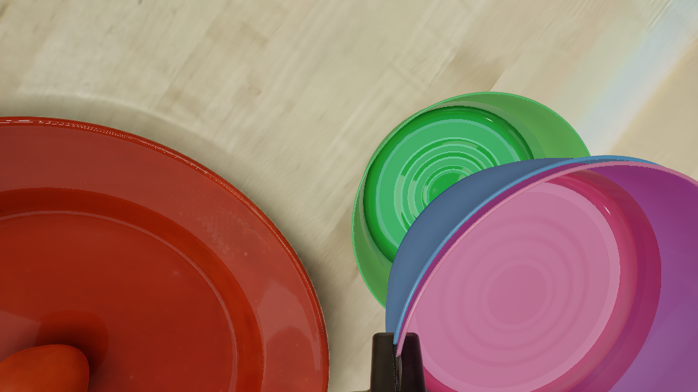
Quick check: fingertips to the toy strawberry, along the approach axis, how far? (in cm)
8.0 cm
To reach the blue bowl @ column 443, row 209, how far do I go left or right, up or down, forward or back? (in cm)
1.5 cm right, 4.0 cm up, 1.8 cm forward
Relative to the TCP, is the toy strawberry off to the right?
nope
